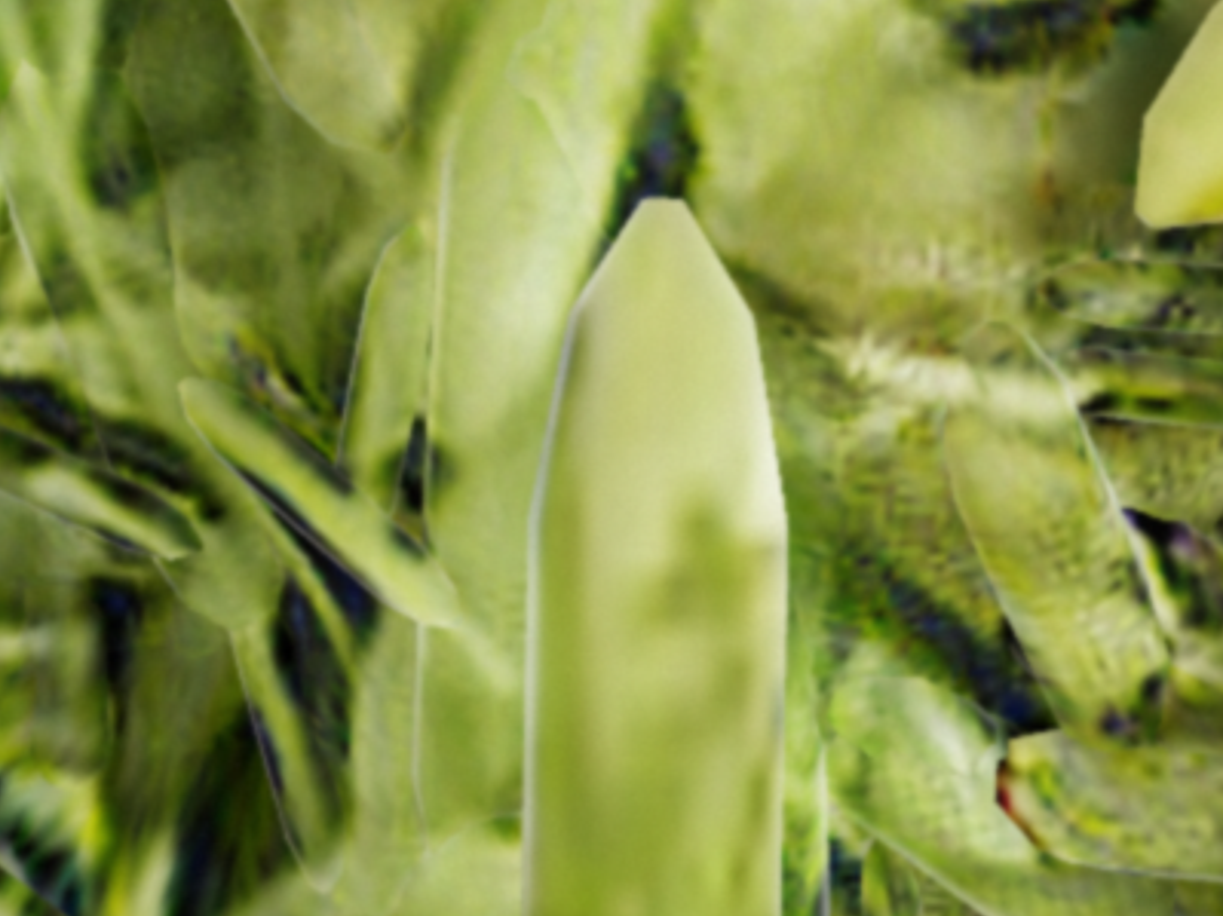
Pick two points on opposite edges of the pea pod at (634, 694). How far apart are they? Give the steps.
Physical size ≈ 1.3 cm
Endpoints: (524, 692), (783, 697)
Size in the image = √((783 − 524)² + (697 − 692)²) = 259 px
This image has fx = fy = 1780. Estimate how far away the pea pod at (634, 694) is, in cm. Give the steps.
Distance = focal length × physical size / size in the image = 1780 × 1.3 / 259 = 8.9 cm
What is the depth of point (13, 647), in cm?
15.2
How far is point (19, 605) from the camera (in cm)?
15.5
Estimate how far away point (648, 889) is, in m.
0.088
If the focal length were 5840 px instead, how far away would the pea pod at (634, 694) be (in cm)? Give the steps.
Distance = focal length × physical size / size in the image = 5840 × 1.3 / 259 = 29.3 cm
